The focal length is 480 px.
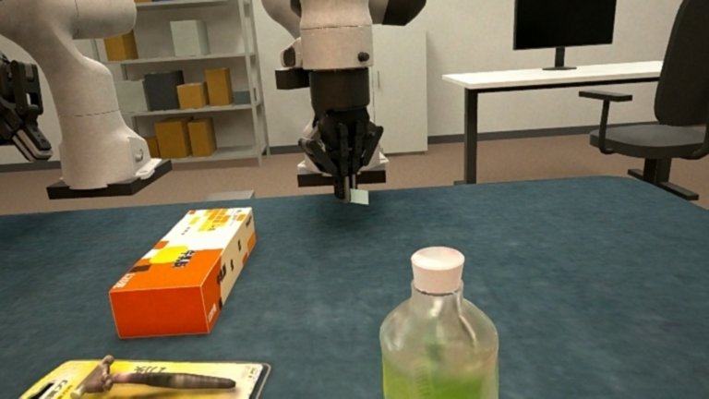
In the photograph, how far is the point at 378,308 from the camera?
49.3 centimetres

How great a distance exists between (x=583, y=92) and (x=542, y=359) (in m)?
2.14

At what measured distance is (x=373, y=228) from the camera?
2.302 feet

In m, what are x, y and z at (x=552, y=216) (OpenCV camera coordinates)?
(0.288, 0.025, 0.703)

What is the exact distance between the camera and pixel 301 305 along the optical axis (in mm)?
507

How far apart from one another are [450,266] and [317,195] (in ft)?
2.11

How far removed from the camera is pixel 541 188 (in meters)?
0.83

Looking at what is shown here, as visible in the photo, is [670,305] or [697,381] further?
[670,305]

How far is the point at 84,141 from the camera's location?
92.6 centimetres

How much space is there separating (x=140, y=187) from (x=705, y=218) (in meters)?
0.98

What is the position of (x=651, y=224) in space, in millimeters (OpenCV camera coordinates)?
(401, 34, 652)

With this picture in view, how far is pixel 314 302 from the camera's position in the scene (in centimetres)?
51.1

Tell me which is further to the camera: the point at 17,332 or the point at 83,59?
the point at 83,59

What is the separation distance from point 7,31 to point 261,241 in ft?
1.95

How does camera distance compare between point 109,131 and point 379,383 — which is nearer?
point 379,383

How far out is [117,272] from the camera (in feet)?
2.01

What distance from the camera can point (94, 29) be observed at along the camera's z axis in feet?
2.99
